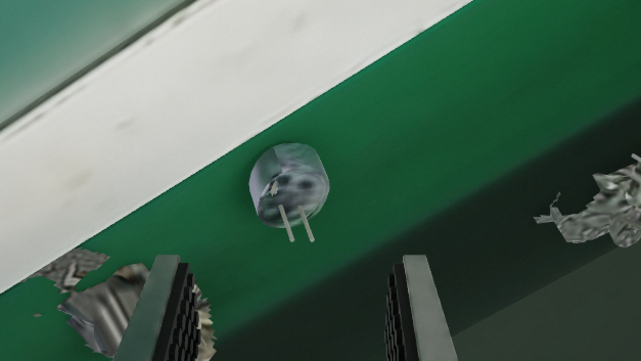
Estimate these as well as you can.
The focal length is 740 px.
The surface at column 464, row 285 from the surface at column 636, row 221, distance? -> 3.1 inches
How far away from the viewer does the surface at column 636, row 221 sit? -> 12.4 inches
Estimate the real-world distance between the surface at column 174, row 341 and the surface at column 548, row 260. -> 9.7 inches
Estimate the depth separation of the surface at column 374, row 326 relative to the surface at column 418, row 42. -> 4.3 inches
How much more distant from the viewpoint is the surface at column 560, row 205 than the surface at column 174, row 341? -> 7.1 inches
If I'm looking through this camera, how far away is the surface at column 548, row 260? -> 13.3 inches
